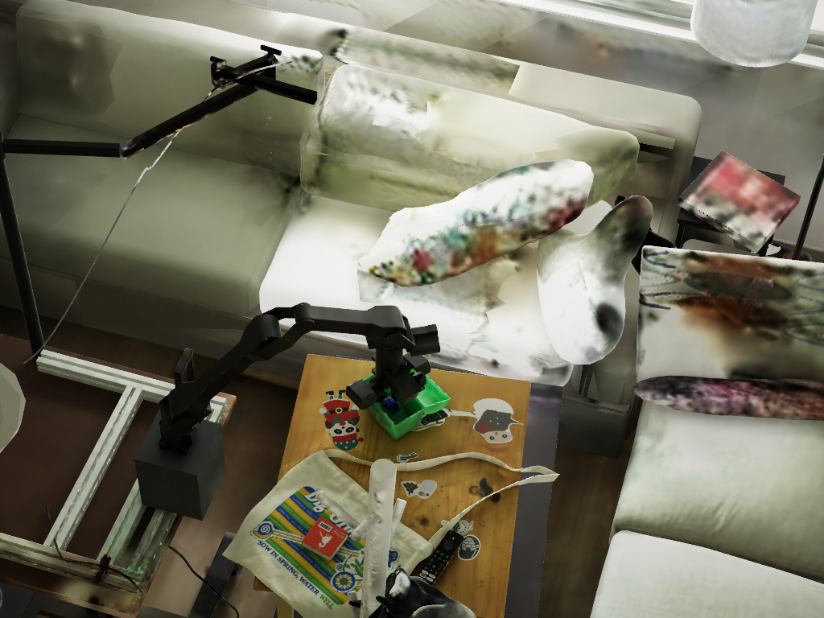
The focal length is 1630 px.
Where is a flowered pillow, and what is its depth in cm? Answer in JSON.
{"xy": [419, 232], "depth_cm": 439.5}
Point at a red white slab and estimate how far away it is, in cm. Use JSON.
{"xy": [743, 212], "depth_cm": 441.2}
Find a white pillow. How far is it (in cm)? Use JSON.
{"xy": [581, 286], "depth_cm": 419.0}
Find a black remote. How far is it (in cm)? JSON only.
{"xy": [446, 549], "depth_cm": 326.7}
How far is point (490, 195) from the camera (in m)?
4.379
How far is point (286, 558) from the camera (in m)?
3.254
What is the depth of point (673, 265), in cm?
409.0
